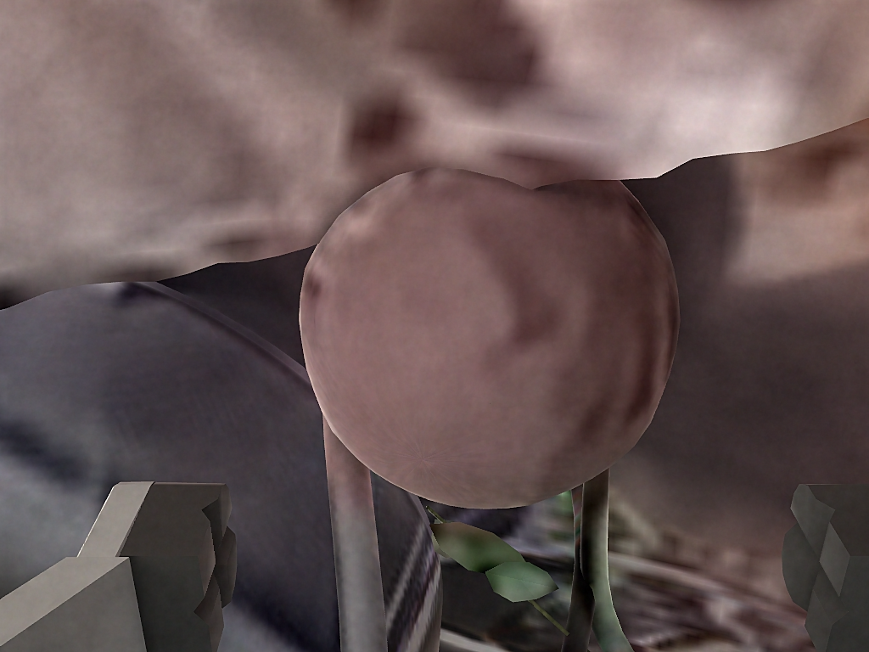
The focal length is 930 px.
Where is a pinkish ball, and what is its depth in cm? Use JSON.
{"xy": [473, 334], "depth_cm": 14.2}
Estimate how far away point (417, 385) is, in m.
0.144
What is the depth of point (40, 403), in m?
0.205
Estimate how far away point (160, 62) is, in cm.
14.3
